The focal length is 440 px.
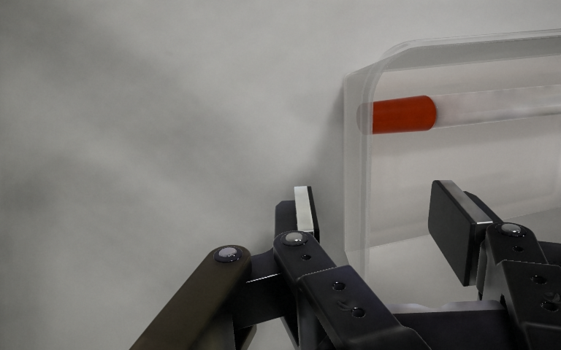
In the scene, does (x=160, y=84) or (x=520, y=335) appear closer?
(x=520, y=335)

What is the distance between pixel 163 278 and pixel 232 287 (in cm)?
9.8

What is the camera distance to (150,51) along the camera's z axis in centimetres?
16.0

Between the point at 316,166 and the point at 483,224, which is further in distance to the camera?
the point at 316,166

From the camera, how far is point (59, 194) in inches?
6.55

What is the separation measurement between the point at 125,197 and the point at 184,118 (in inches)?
1.57

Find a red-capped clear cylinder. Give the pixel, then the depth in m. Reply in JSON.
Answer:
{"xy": [418, 106], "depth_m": 0.183}

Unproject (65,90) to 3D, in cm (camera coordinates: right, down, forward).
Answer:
(-7.7, -3.0, 15.6)

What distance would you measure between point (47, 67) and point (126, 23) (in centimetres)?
3.1

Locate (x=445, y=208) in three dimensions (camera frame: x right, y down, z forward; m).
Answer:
(0.056, 0.011, 0.148)

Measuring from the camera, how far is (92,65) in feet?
0.511

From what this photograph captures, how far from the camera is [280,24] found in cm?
17.2

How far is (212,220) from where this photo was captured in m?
0.190

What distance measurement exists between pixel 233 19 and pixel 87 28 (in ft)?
0.171

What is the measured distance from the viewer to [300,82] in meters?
0.182

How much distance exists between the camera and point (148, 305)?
0.633ft

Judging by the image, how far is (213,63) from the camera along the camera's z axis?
0.553 feet
